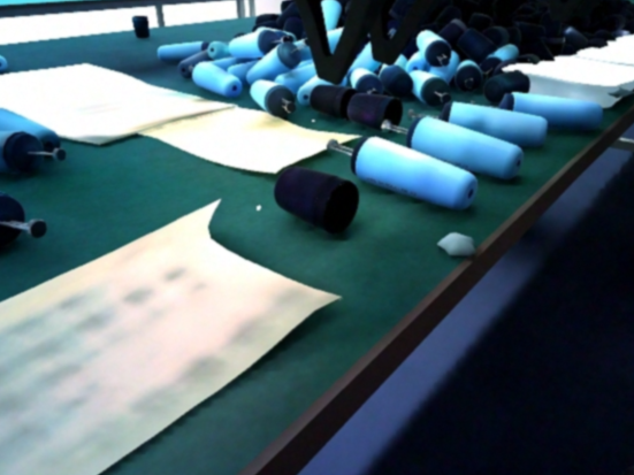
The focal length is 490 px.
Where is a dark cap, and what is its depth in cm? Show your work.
Pixel: (334, 208)
Endpoints: (275, 185), (356, 212)
Size in the image = sqrt((356 - 275)^2 + (212 - 185)^2) = 85 px
Physical size: about 5.7 cm
Distance = focal length * physical size / size in the image = 490 * 5.7 / 85 = 32.9 cm
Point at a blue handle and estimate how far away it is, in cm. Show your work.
Pixel: (16, 147)
Endpoints: (0, 131), (0, 172)
Size in the image = 172 - 131 = 41 px
Physical size: about 3.4 cm
Distance = focal length * physical size / size in the image = 490 * 3.4 / 41 = 40.6 cm
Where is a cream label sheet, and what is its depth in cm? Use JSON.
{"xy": [9, 443], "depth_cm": 17.7}
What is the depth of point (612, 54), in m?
0.757
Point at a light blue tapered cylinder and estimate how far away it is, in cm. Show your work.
Pixel: (424, 170)
Endpoints: (394, 190), (408, 148)
Size in the image = sqrt((408 - 394)^2 + (190 - 148)^2) = 44 px
Physical size: about 3.3 cm
Distance = focal length * physical size / size in the image = 490 * 3.3 / 44 = 36.8 cm
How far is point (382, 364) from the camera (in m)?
0.225
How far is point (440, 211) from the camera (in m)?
0.342
